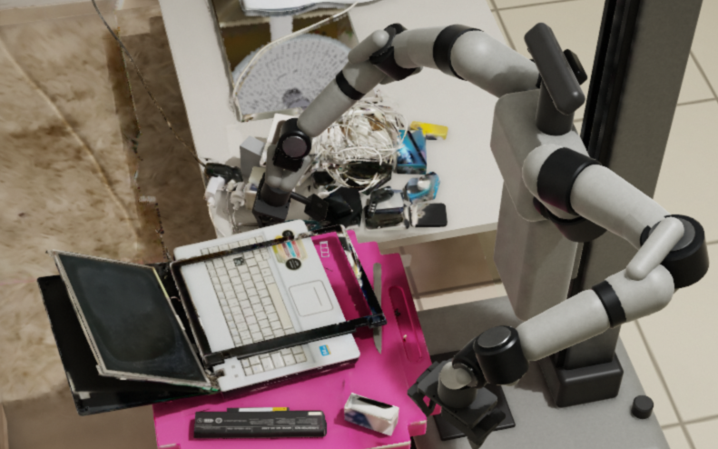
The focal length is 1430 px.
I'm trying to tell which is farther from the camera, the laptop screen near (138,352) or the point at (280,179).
I think the point at (280,179).
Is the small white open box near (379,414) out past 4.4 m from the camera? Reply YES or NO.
NO
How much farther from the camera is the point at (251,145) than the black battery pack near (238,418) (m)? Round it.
About 0.6 m further away.
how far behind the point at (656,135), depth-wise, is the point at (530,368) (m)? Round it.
Around 0.5 m deeper.
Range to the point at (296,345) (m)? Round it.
Close to 2.5 m.
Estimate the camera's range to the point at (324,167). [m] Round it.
That's 3.0 m.
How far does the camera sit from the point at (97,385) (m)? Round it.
About 2.4 m.
